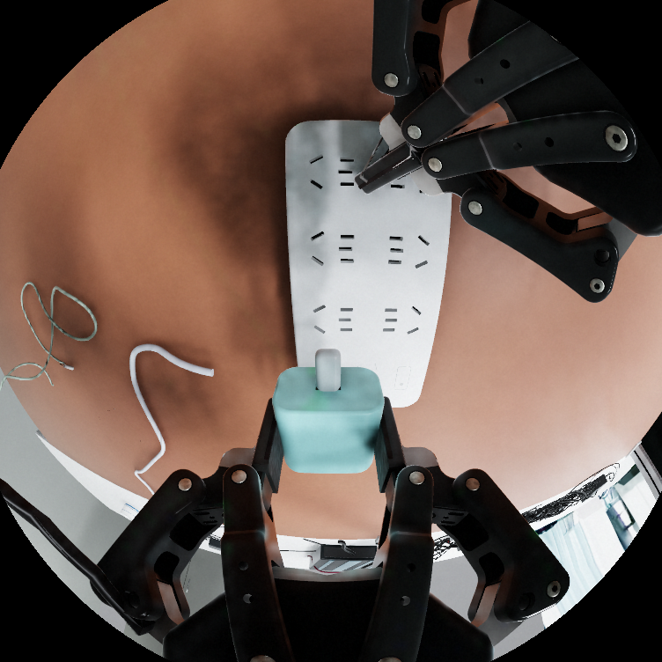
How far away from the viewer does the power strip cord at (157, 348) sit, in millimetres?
Approx. 186 mm.
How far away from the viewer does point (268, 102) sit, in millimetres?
Approx. 105 mm.
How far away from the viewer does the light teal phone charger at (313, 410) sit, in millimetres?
Approx. 86 mm.
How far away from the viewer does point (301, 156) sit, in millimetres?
Approx. 105 mm.
